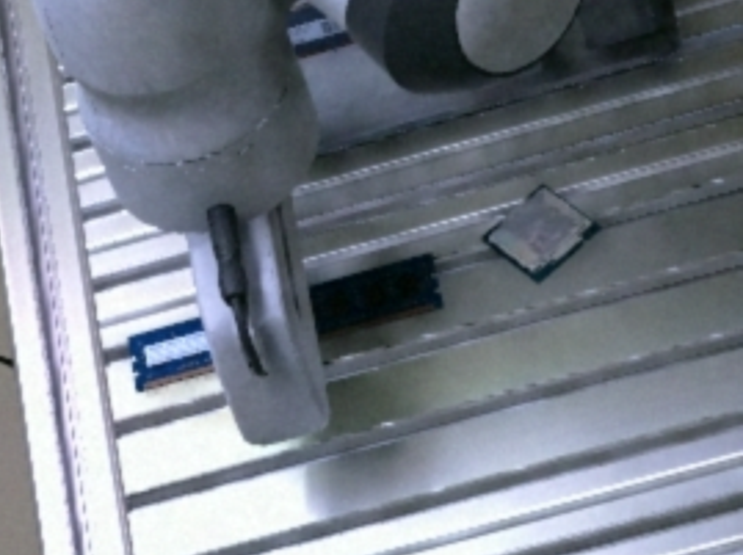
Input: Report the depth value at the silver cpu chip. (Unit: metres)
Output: 2.27 metres
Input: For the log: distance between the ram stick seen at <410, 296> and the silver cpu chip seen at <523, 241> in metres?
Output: 0.05 metres
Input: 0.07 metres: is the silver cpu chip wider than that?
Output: no
